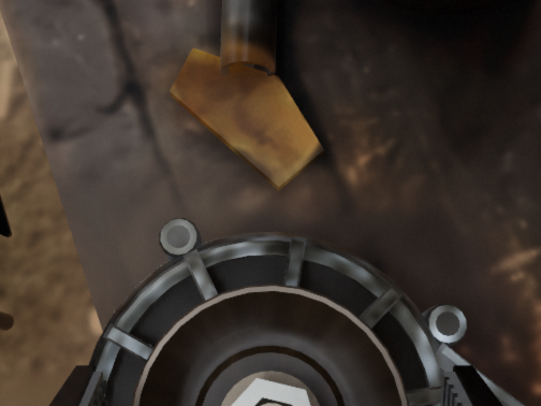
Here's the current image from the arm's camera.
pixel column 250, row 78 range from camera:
33.2 centimeters
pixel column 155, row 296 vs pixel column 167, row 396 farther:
pixel column 155, row 296
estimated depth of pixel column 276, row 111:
32.9 centimeters
